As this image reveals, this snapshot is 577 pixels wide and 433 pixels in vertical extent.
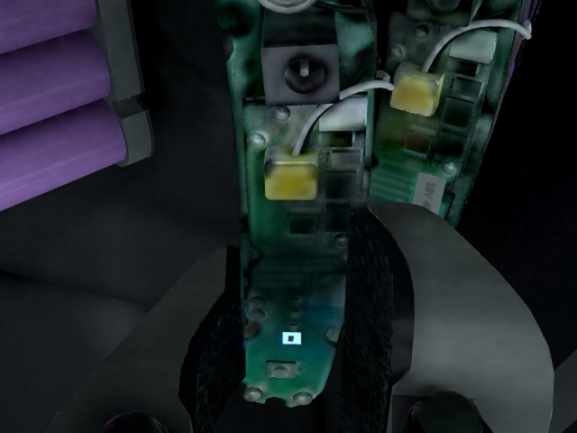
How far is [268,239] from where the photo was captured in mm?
127

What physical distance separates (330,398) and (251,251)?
170mm

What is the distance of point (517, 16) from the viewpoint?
12.6cm

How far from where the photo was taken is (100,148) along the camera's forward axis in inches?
8.02

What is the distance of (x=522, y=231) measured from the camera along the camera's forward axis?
20.0cm

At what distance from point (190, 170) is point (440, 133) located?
0.431 ft

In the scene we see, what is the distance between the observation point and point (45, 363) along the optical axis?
0.257m

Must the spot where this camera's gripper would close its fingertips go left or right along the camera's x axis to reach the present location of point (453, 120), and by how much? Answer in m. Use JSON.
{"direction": "right", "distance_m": 0.030}

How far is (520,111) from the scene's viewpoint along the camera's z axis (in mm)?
217

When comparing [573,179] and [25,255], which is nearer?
[573,179]

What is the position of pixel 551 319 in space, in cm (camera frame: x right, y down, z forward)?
(6.8, 2.7, 17.9)

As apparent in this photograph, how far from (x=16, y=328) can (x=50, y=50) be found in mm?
122

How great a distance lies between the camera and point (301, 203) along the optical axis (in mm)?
121

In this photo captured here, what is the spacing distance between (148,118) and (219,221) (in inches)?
2.66

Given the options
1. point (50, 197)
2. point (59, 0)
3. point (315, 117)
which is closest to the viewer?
point (315, 117)

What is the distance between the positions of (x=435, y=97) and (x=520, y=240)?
0.087m

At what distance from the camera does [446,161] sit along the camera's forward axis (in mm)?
139

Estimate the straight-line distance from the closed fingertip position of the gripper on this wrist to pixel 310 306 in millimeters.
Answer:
13

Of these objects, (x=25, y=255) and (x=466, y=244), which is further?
(x=25, y=255)

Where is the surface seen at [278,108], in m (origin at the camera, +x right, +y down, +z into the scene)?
(-0.002, -0.017, 0.108)

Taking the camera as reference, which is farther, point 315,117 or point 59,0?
point 59,0

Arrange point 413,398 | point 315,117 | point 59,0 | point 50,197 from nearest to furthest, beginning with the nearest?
point 413,398
point 315,117
point 59,0
point 50,197

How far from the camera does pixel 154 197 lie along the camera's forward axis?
0.257 meters

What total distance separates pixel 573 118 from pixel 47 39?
14.5 centimetres

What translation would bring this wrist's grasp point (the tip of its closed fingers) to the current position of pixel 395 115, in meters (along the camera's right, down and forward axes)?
(0.020, -0.028, 0.006)

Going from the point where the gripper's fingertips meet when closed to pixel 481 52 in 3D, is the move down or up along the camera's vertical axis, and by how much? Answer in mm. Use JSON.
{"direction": "up", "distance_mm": 36}

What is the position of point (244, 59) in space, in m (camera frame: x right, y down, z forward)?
(-0.007, -0.026, 0.113)
